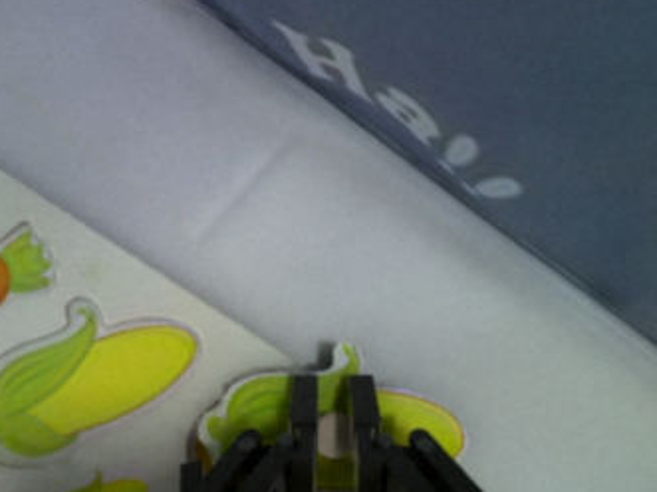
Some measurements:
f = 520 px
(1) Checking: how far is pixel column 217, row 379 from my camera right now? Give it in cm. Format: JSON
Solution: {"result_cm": 18.8}
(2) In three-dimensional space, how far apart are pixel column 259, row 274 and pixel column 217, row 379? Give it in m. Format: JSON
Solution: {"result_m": 0.042}
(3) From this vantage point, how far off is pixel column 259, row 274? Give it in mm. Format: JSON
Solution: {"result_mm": 203}
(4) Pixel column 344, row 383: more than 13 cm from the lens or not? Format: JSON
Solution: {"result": true}
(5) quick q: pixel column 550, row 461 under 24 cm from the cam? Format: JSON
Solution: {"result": true}
